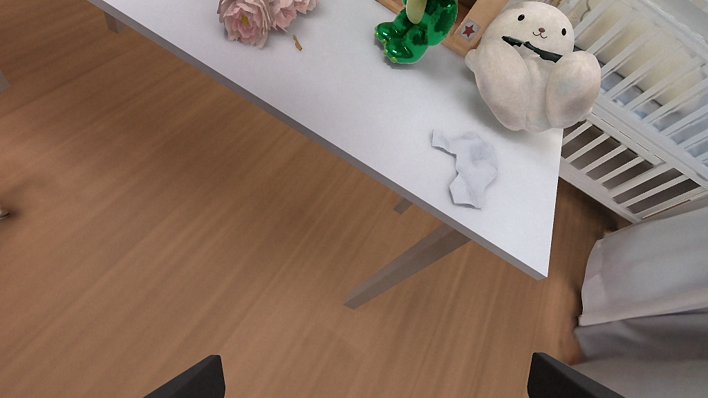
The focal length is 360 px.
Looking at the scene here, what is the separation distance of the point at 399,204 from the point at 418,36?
31.00 inches

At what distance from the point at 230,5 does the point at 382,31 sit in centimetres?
25.1

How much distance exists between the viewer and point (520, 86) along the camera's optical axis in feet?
1.808

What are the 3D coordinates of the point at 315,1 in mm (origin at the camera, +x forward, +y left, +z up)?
(592, 64, 328)

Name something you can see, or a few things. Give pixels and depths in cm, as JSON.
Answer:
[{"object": "crumpled white wipe", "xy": [482, 157], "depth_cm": 58.9}, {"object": "pink flower", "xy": [256, 27], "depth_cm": 52.1}, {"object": "green bear figurine", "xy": [399, 37], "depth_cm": 61.8}, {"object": "white rabbit plush toy", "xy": [538, 84], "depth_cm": 57.2}]

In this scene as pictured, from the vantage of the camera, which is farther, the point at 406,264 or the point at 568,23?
the point at 406,264

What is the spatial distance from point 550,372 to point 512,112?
0.566 m

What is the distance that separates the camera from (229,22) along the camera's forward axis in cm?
50.7

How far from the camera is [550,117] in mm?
570

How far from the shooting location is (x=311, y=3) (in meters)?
0.590

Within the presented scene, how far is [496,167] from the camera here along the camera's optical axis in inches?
23.18

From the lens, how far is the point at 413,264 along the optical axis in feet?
2.515

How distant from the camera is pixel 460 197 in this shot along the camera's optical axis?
518mm

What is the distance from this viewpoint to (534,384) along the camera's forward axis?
0.099 m

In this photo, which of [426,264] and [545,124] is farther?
[426,264]

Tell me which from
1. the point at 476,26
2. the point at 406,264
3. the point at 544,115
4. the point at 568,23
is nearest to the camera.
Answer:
the point at 544,115

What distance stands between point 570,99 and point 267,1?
17.88 inches

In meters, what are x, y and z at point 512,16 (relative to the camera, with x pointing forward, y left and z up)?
(0.618, -0.275, 0.317)
